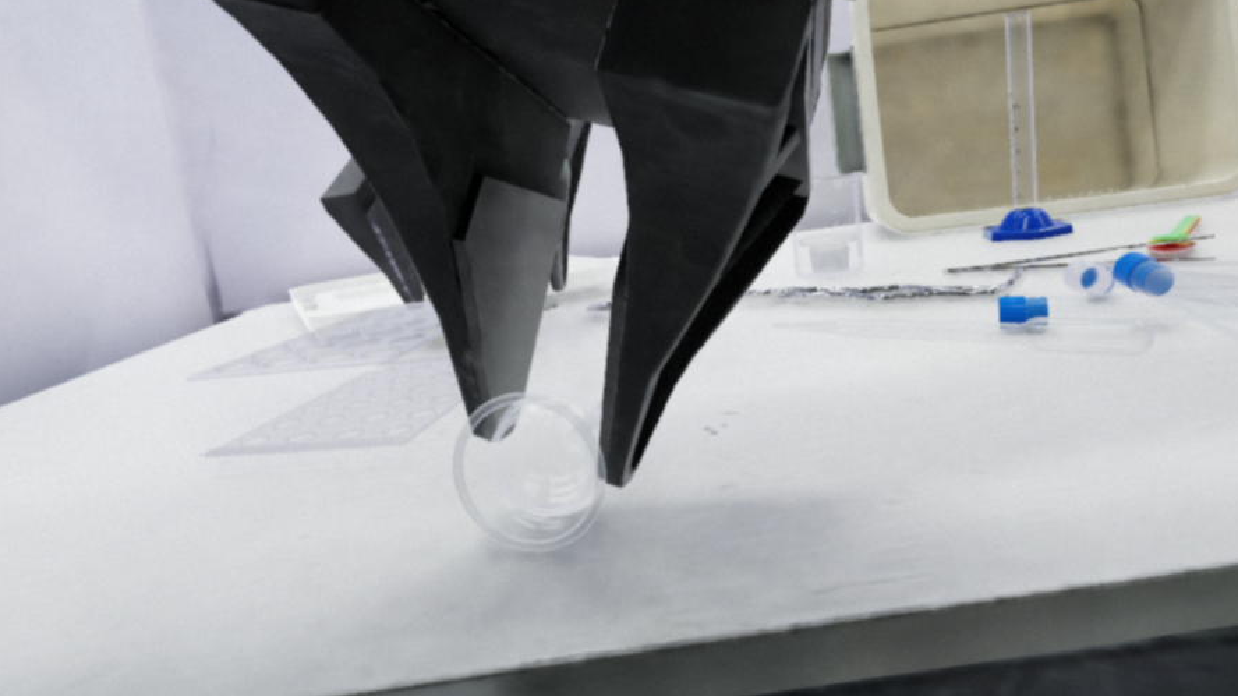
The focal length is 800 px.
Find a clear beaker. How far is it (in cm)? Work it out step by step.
Pixel: (838, 215)
Edges: (826, 175), (828, 278)
Span in the image = sqrt((828 - 826)**2 + (278 - 175)**2) = 103 px
Physical span ~ 6.2 cm
Distance from the camera = focal length * physical span / span in the image = 800 * 6.2 / 103 = 48.2 cm
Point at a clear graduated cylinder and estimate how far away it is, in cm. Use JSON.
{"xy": [1022, 119], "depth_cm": 54.4}
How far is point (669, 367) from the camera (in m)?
0.19
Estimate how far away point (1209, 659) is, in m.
0.13
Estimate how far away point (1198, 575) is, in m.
0.14
